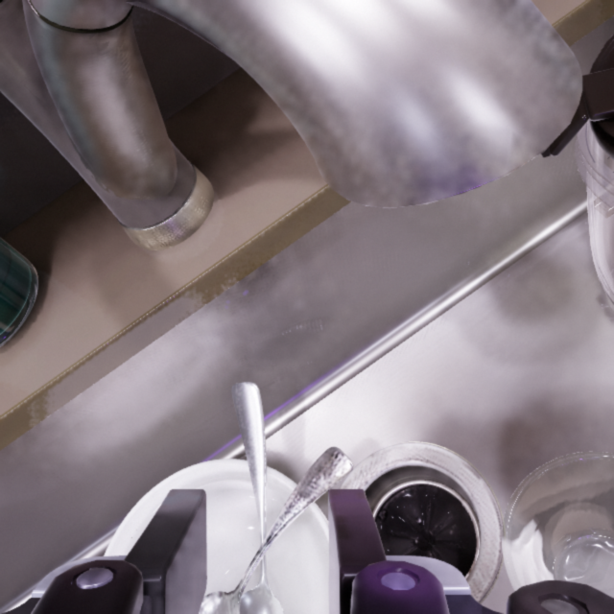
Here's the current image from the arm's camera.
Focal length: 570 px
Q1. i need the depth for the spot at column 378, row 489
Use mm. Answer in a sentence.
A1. Looking through the camera, the spot at column 378, row 489 is about 439 mm away.

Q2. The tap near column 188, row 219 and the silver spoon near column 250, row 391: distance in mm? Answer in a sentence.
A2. Taking depth into account, the tap near column 188, row 219 and the silver spoon near column 250, row 391 are 121 mm apart.

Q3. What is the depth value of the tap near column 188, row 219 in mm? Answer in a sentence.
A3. The depth of the tap near column 188, row 219 is 313 mm.

